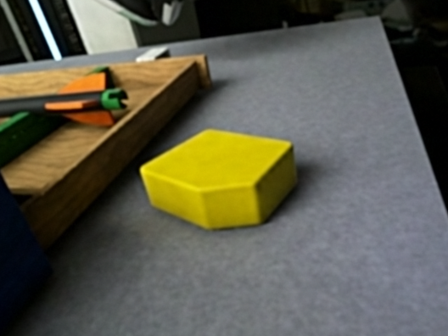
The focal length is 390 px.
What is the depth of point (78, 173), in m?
0.157
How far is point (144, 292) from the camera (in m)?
0.124
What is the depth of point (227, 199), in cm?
13.6
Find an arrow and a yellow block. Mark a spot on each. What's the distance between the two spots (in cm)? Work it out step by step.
Arrow: pixel (89, 108), depth: about 20.9 cm
Yellow block: pixel (246, 180), depth: about 13.4 cm
Gap in the image plane: about 8.7 cm
Depth gap = 20.9 - 13.4 = 7.5 cm
Distance = sqrt(gap in the image plane^2 + depth gap^2) = sqrt(8.7^2 + 7.5^2) = 11.5 cm
